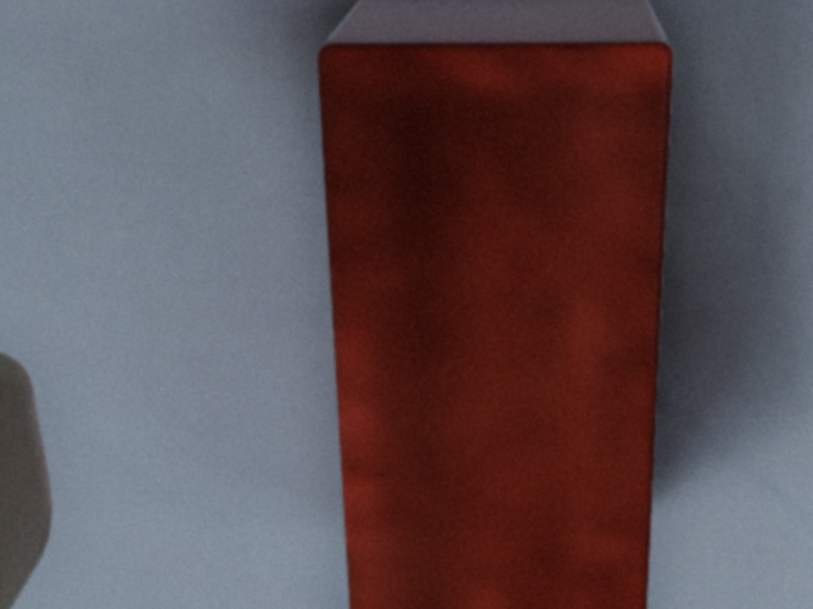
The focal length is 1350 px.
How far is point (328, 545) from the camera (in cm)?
15.8
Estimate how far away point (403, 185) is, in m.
0.110
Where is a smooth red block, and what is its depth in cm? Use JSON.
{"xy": [477, 162], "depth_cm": 10.9}
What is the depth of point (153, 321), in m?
0.146
